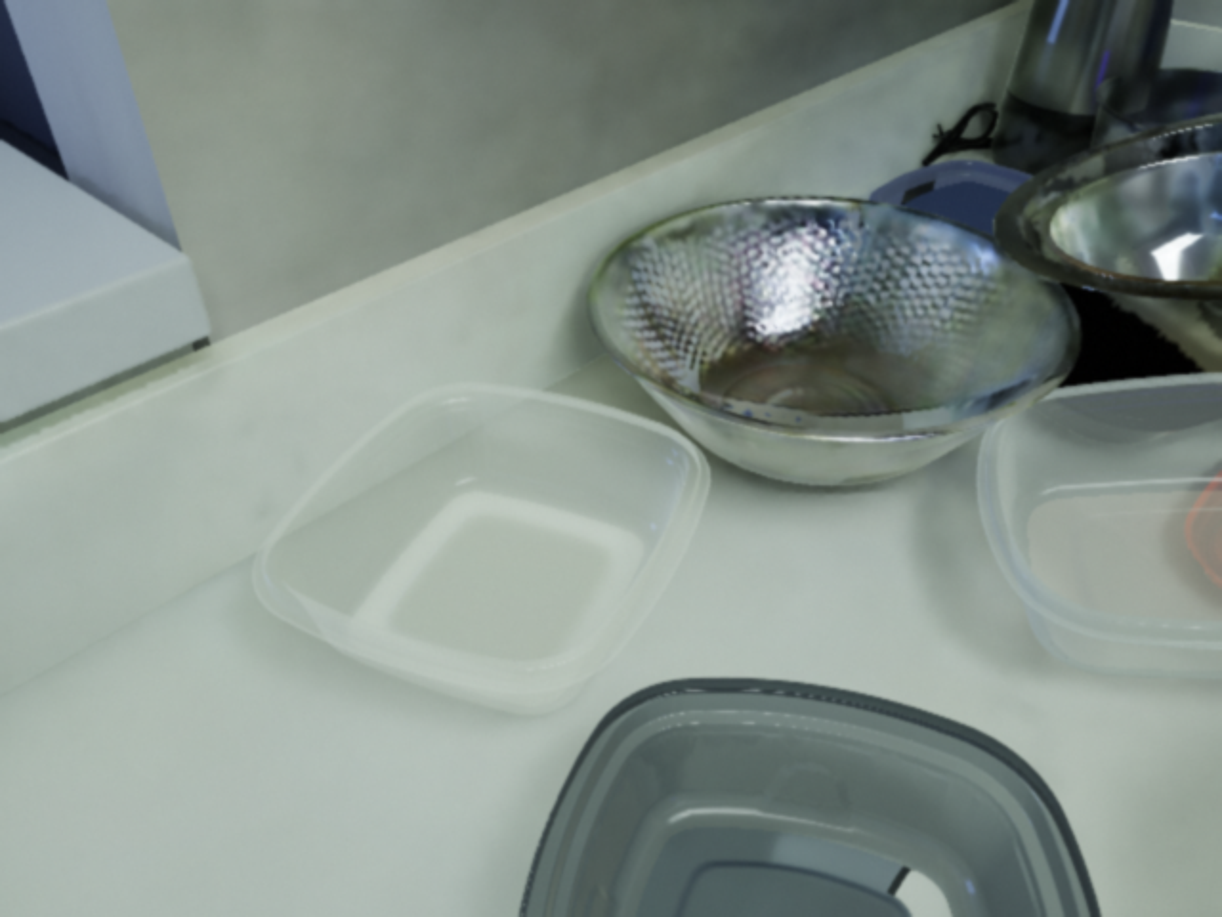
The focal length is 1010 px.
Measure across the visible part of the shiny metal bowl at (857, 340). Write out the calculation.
True size ≈ 24.5 cm
Opposite edges: (598, 340), (1080, 340)
Size in the image = 1080 - 598 = 482 px
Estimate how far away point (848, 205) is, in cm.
64.6
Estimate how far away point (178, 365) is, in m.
0.455
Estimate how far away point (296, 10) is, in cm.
43.3
